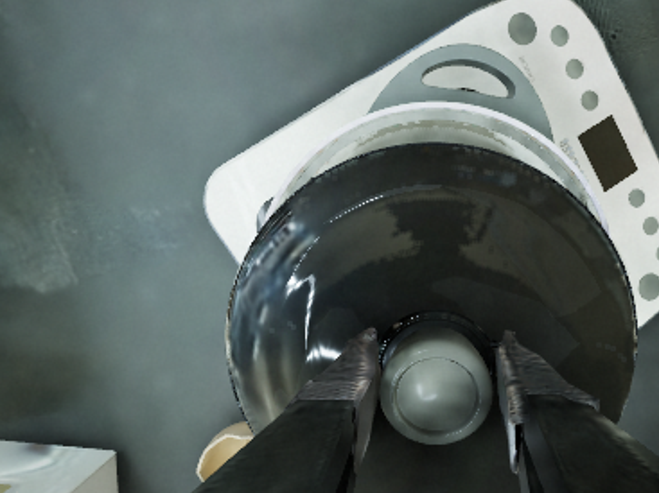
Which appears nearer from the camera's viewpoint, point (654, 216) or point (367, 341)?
point (367, 341)

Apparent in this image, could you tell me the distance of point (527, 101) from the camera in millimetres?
148

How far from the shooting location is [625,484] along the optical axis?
0.06 metres

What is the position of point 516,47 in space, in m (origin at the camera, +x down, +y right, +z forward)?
(-0.080, 0.075, 0.191)

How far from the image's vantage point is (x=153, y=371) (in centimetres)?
28.9

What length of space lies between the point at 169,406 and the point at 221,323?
5.8cm

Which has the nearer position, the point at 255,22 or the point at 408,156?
the point at 408,156

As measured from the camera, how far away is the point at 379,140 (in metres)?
0.20

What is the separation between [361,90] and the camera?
0.20 metres

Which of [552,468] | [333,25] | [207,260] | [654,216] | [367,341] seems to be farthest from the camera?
[207,260]

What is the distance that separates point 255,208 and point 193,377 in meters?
0.12

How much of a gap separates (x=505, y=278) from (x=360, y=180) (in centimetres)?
4.4

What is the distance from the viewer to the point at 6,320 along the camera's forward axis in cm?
29.7

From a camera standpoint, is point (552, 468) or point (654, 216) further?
point (654, 216)

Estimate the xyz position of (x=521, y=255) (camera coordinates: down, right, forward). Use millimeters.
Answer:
(2, 48, 117)

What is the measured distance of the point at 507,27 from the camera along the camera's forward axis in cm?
19.0

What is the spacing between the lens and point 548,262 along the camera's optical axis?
0.382 feet

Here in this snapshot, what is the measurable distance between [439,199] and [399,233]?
0.042 feet

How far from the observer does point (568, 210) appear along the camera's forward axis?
118mm

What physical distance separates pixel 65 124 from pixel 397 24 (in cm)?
16.5

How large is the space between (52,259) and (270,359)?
0.634ft

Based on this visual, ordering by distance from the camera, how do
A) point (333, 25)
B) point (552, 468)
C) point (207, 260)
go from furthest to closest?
point (207, 260) → point (333, 25) → point (552, 468)

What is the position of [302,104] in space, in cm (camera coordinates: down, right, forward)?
(-6.7, -1.1, 24.4)
